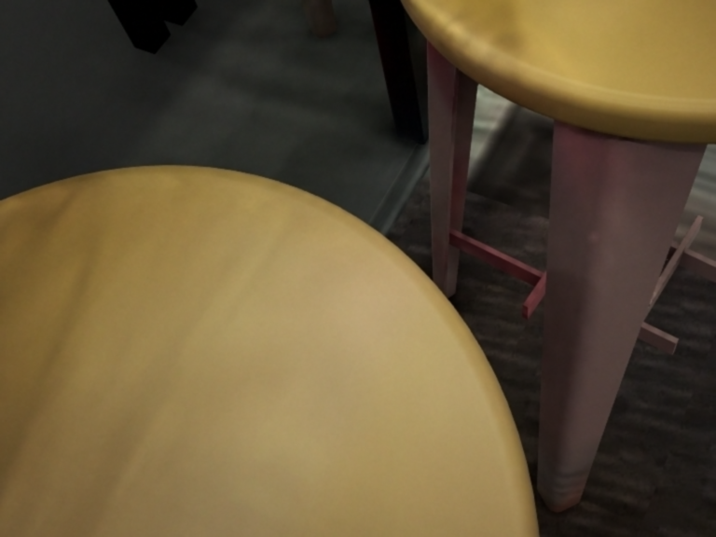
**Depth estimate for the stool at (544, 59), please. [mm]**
369 millimetres

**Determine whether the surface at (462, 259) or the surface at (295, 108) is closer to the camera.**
The surface at (462, 259)

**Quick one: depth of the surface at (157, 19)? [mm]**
1333 millimetres

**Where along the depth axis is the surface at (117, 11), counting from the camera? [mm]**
1300 millimetres

